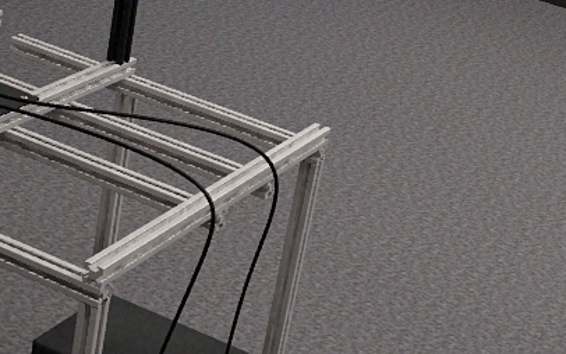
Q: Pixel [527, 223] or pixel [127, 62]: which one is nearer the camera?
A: pixel [127, 62]
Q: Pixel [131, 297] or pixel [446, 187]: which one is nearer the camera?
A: pixel [131, 297]
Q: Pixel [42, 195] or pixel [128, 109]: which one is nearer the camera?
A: pixel [128, 109]
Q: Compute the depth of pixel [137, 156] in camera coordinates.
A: 3.14 meters
